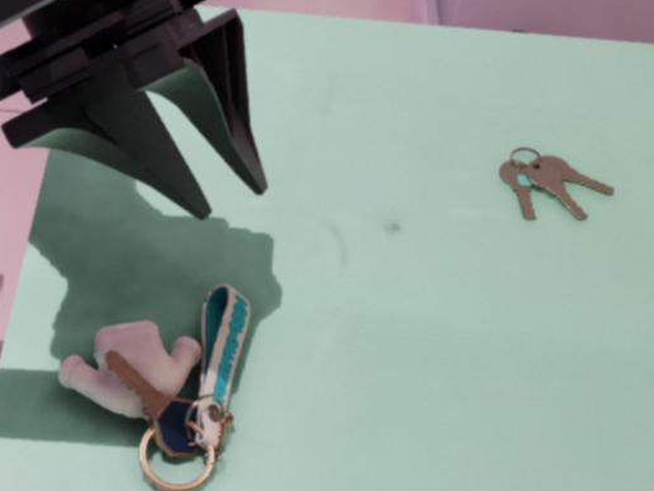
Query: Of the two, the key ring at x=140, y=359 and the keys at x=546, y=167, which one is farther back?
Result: The keys sits farther back.
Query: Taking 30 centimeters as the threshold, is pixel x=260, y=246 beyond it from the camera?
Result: yes
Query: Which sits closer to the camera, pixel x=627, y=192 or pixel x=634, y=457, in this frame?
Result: Going with pixel x=634, y=457.
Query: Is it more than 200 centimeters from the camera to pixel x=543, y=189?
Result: no
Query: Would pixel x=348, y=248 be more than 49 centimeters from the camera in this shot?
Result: yes
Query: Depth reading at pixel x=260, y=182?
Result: The camera is 54.5 centimeters from pixel x=260, y=182.
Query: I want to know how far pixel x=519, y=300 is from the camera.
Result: About 61.2 centimeters.
